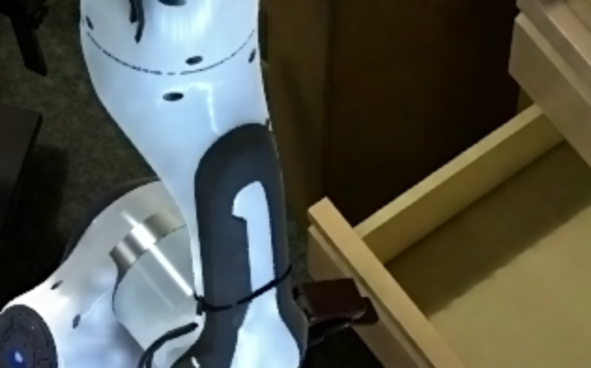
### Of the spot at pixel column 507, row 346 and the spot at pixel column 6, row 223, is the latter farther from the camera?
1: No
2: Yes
2

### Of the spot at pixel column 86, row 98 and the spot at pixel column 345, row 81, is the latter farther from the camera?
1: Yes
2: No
2

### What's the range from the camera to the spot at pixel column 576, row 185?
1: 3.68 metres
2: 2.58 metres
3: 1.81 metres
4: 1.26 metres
2

